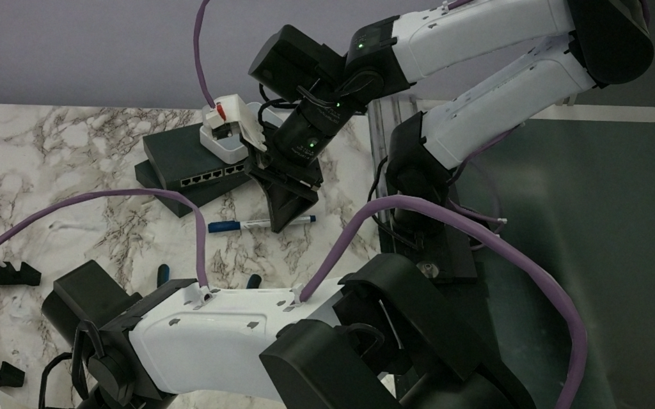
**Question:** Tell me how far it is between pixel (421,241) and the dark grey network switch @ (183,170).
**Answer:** 321 mm

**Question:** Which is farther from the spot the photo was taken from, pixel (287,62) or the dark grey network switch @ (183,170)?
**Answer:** the dark grey network switch @ (183,170)

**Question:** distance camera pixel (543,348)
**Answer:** 892 mm

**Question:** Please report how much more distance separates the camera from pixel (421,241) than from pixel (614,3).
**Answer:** 227 mm

